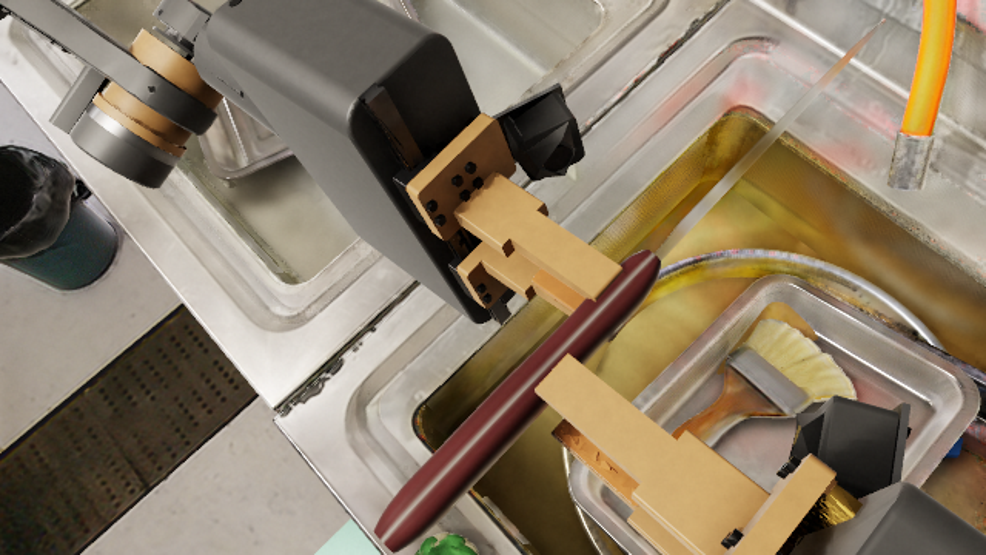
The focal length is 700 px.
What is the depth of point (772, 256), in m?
0.66
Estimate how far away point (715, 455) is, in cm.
16.7
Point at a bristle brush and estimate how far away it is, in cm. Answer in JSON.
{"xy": [792, 363], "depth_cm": 62.8}
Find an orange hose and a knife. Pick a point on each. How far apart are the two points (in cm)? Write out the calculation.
Orange hose: at (915, 154), depth ≈ 50.0 cm
Knife: at (458, 452), depth ≈ 19.8 cm
Gap across the image ≈ 34.2 cm
Depth gap = 50.0 − 19.8 = 30.2 cm
Distance = √(gap across the image² + depth gap²) = √(34.2² + 30.2²) = 45.6 cm
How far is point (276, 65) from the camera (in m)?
0.23
